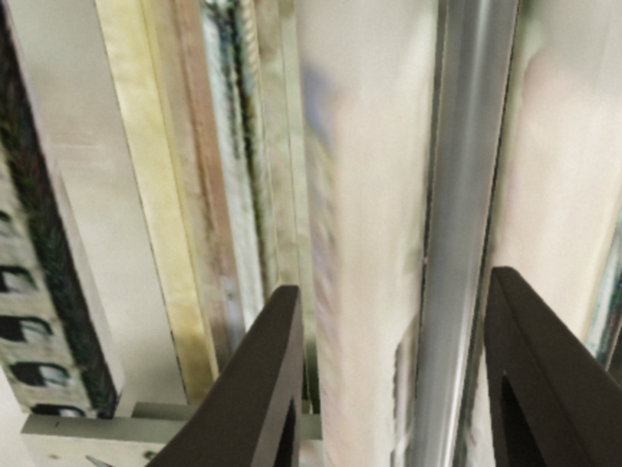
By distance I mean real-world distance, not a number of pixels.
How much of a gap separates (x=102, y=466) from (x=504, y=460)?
50.5 centimetres

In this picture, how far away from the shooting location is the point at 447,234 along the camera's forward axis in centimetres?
19.4

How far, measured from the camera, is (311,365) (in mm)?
634

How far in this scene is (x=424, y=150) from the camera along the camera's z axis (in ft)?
0.627

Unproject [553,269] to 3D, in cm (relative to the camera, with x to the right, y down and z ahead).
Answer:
(6.5, 0.9, 20.0)

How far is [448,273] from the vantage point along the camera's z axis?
0.665 feet

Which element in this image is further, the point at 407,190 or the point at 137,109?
the point at 137,109

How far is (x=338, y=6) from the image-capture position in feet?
0.517

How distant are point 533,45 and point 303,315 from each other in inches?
17.49

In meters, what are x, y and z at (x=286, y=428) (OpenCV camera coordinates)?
(-0.003, 0.026, 0.104)

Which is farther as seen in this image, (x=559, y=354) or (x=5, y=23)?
(x=5, y=23)

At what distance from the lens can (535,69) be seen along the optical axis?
16.7 centimetres

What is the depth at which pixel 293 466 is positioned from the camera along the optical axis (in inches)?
4.15

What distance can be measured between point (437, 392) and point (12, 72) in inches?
10.35

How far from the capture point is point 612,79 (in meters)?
0.160

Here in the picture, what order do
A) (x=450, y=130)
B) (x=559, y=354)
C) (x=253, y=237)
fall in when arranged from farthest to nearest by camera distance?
(x=253, y=237)
(x=450, y=130)
(x=559, y=354)

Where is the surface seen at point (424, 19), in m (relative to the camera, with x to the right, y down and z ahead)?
(0.025, -0.047, 0.164)

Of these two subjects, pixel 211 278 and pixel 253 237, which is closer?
pixel 253 237

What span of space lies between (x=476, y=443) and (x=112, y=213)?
51.79 inches

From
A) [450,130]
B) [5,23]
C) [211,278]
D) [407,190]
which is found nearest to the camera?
[450,130]

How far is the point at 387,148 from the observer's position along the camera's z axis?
182 mm

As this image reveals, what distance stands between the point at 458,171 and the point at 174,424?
0.412 metres

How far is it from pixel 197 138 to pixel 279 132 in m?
0.056
